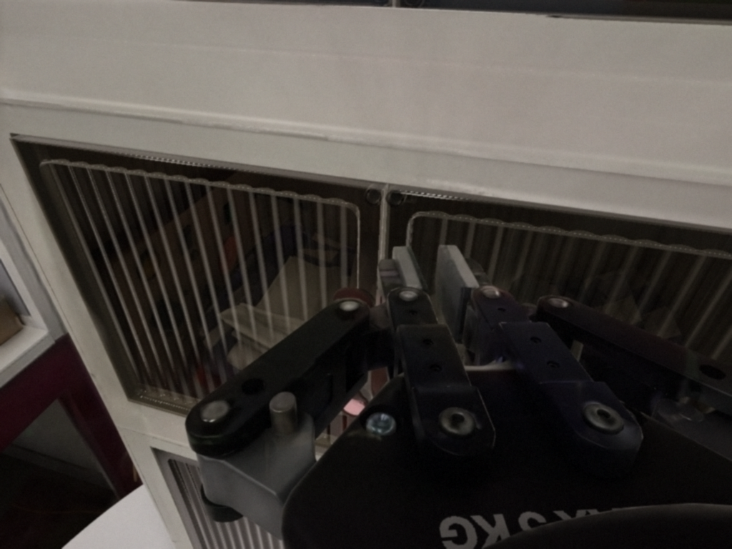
What is the distance between the camera and the spot at pixel (387, 143)? Measure in cm. Answer in JSON.
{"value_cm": 16.6}
The spot at pixel (326, 115) — depth? Measure in cm. Answer in JSON.
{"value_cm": 16.7}
How far from the camera would you say the spot at pixel (312, 479) is? Measure in cm. Answer in JSON.
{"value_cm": 7.2}
depth from camera for the spot at pixel (597, 419)
Measure in cm. Answer in JSON.
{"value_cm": 7.4}
How far do you reckon the spot at pixel (387, 143) is from the spot at pixel (597, 419)? Measure in cm. Answer in JSON.
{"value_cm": 12.3}
Can you estimate how far the spot at pixel (534, 341) is from the spot at pixel (622, 419)? Measure in cm. Answer in JSON.
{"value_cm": 2.8}
Is the spot at pixel (534, 341) in excess of 16 cm from the lens? Answer in JSON.
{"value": false}
what is distance of the spot at pixel (635, 478) to the camera
Measure in cm. Answer in JSON.
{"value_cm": 7.4}
